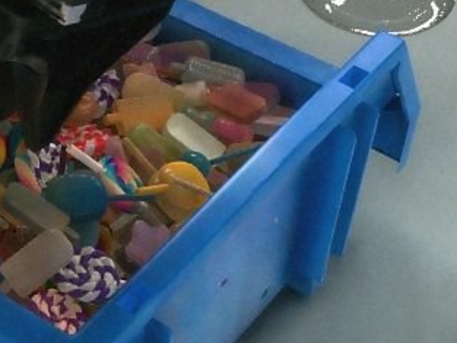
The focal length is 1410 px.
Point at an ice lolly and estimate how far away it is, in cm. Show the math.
Location: (197, 69)
Edge pixels: (169, 68), (245, 75)
Size in pixels = √((245 - 169)² + (75 - 68)²) = 76 px
True size ≈ 3.2 cm
Distance = focal length × true size / size in pixels = 1410 × 3.2 / 76 = 59.4 cm
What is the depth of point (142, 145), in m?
0.56
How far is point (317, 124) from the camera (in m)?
0.49
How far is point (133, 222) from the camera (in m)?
0.55
